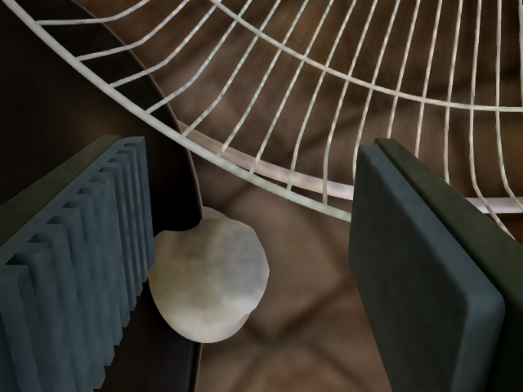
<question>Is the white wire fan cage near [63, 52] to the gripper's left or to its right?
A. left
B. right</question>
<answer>A.</answer>
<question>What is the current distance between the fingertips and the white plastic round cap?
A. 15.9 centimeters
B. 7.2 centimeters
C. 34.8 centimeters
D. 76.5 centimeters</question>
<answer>B.</answer>
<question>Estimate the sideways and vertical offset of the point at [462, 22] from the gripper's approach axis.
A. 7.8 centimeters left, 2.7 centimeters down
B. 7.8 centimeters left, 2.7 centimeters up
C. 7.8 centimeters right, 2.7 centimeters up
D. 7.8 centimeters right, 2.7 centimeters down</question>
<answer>C.</answer>
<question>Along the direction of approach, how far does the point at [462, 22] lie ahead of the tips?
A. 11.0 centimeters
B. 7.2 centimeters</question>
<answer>A.</answer>
